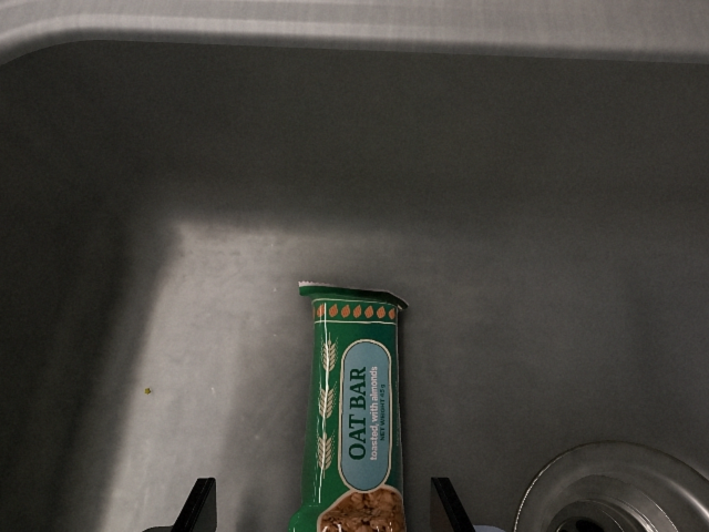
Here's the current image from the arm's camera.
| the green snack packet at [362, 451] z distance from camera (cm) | 20.1 |
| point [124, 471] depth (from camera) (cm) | 21.2 |
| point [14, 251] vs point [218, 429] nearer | point [14, 251] |
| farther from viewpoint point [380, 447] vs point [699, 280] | point [699, 280] |
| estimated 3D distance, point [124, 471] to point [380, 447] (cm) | 12.1 |
